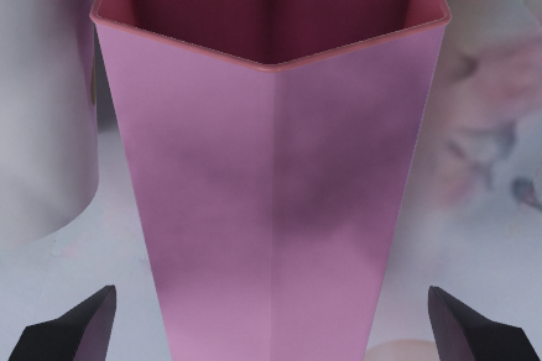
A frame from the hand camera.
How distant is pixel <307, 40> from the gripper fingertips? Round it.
Roughly 0.06 meters.
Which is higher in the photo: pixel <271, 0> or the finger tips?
Pixel <271, 0>.
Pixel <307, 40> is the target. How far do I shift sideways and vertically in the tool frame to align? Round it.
0.01 meters to the right, 0.06 meters up.
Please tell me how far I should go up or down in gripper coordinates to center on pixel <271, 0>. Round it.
0.07 meters up.
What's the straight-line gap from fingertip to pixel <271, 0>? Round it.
Roughly 0.07 meters.
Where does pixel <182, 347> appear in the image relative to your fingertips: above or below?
Below.
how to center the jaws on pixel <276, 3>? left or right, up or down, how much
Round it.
0.00 meters to the right, 0.07 meters up.
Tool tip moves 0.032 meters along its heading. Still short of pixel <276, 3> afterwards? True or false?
False.
